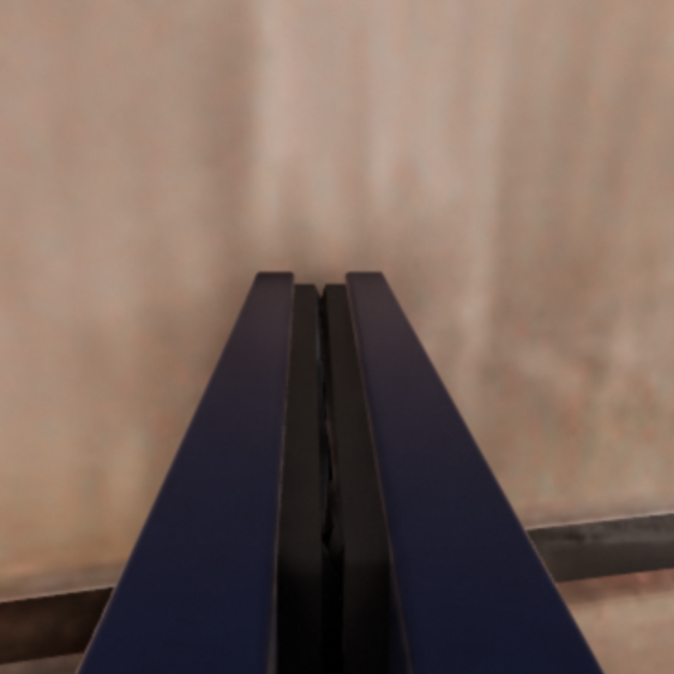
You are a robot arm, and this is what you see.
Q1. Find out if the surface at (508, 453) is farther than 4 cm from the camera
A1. yes

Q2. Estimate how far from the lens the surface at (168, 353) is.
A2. 8.6 cm

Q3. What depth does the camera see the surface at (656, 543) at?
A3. 31.8 cm

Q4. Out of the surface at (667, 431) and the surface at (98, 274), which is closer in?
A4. the surface at (98, 274)

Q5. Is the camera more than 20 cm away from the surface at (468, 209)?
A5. no

